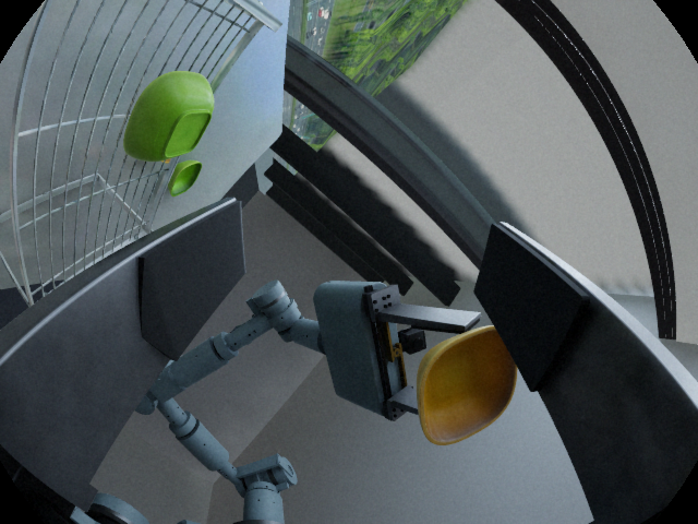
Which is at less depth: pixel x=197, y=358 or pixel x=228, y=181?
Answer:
It's pixel x=197, y=358.
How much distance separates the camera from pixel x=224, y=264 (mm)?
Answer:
The camera is 82 millimeters from pixel x=224, y=264.
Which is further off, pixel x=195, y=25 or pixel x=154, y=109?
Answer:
Pixel x=195, y=25, I'd say.
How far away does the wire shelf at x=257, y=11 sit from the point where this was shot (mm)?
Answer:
150 millimeters.
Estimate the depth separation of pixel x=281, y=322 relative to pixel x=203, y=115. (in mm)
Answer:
Around 208 millimeters deeper.
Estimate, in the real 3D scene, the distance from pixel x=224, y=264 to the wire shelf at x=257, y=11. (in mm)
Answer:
They're about 218 millimeters apart.
